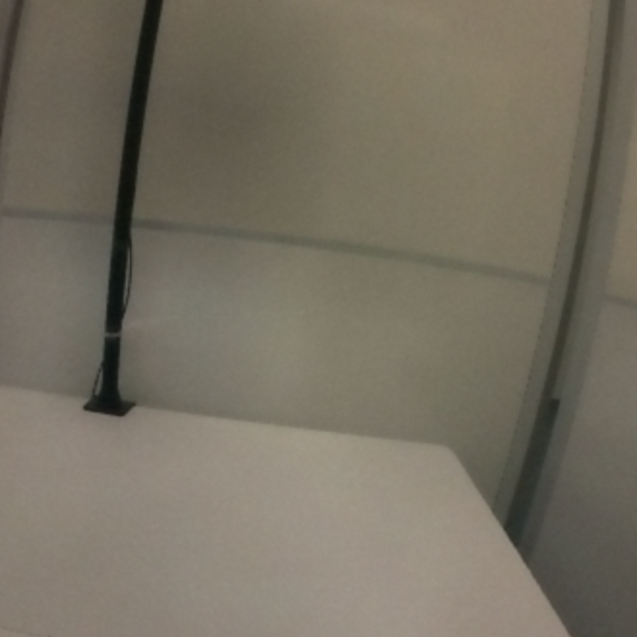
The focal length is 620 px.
pixel x=343, y=525 distance from lens:
28.3 in
Euclidean pixel x=306, y=78–pixel x=558, y=84:
16.9 in
real distance pixel x=169, y=260 to pixel x=343, y=525:
20.4 in
range to pixel x=558, y=84:
38.2 in
distance camera to pixel x=297, y=392:
41.3 in
